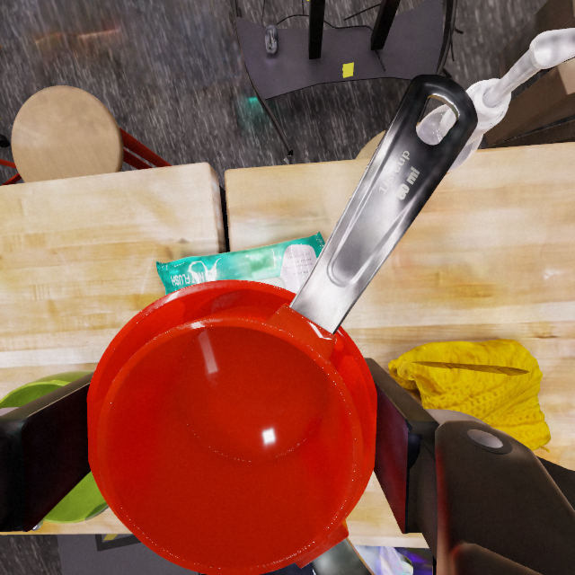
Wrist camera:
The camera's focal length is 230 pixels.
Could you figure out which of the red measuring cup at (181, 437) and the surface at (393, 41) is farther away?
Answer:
the surface at (393, 41)
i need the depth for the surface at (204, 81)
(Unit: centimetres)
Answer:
approximately 122.8 cm
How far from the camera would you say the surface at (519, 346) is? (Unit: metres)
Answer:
approximately 0.289 m
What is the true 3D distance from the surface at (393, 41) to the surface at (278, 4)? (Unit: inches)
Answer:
approximately 27.1 in
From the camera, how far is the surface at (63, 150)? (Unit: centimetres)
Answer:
approximately 65.4 cm
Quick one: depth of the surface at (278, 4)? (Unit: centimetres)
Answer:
approximately 117.1 cm
